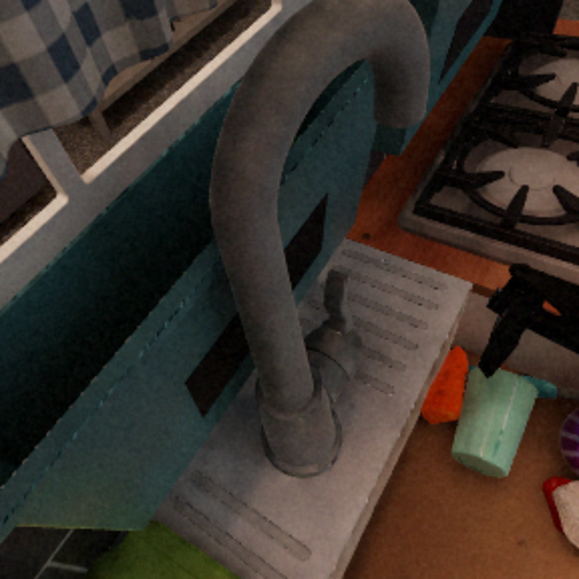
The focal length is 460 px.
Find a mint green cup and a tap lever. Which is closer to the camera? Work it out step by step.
Mint green cup: pixel (497, 409), depth ≈ 32.1 cm
Tap lever: pixel (336, 348), depth ≈ 25.3 cm
Depths: 25.3 < 32.1
Closer to the camera: tap lever
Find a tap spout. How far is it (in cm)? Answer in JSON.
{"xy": [256, 123], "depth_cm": 11.0}
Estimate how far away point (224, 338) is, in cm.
19.8
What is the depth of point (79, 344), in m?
0.18
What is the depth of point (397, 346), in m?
0.31
